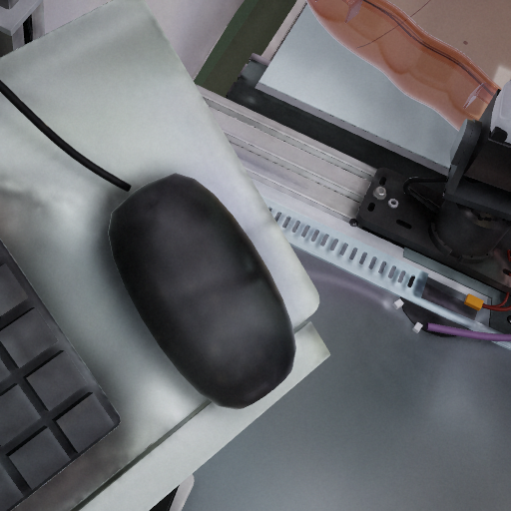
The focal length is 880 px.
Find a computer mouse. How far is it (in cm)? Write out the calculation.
Pixel: (172, 276)
Opposite edges: (138, 188), (269, 393)
Apparent size = √((269 − 138)² + (393 − 188)²) = 243 px
Real size ≈ 10.1 cm
Depth = focal length × real size ÷ apparent size = 880 × 10.1 ÷ 243 = 36.6 cm
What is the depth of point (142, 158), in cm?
38.5
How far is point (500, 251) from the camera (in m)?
0.838
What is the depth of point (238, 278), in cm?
36.0
